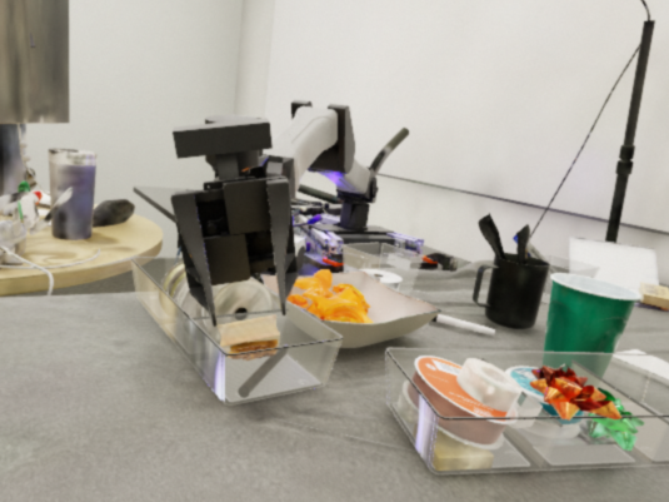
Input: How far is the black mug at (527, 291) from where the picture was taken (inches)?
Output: 30.2
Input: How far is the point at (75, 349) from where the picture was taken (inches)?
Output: 21.1
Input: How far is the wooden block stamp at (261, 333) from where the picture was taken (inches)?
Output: 17.0
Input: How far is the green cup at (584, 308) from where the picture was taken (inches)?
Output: 22.7
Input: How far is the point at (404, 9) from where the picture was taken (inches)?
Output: 82.2
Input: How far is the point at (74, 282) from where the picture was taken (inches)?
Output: 34.3
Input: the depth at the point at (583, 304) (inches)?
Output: 22.7
